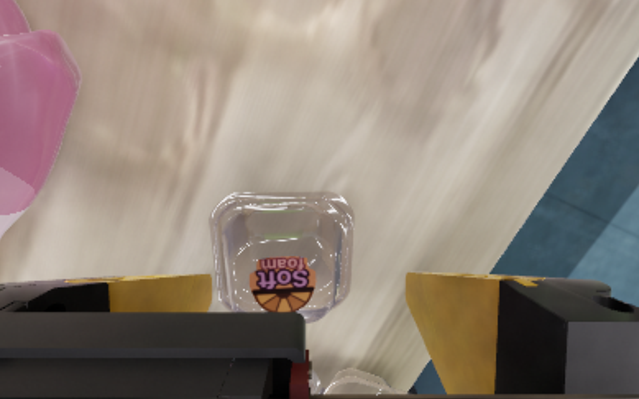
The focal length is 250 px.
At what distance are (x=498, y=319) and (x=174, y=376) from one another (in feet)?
0.24

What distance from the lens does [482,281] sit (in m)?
0.07

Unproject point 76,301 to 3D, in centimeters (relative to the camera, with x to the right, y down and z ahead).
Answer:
(-5.4, 2.2, 5.5)

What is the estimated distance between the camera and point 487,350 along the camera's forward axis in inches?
2.89

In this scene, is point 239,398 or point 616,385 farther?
point 616,385

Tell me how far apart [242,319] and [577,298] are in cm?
7.2

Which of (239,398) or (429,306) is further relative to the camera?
(429,306)

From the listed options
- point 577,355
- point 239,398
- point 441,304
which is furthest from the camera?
point 441,304

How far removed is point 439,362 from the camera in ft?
0.32

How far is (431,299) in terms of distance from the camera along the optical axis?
10.2cm

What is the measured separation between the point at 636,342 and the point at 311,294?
0.336 ft

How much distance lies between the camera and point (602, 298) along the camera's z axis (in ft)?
0.20

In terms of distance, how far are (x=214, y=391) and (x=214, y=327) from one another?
0.01 meters

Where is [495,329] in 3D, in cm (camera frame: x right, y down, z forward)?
(4.6, 3.4, 7.0)

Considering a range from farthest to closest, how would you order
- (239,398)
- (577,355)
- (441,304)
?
(441,304)
(577,355)
(239,398)

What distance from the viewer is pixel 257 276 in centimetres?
12.1

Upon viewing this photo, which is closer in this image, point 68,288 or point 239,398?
point 239,398

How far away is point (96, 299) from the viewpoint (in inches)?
2.36

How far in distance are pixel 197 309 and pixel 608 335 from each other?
0.411ft

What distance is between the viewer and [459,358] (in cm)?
8.6

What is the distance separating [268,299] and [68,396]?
100mm

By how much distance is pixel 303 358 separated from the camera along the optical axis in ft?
0.12

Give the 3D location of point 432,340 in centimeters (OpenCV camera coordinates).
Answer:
(4.3, 5.4, 10.2)
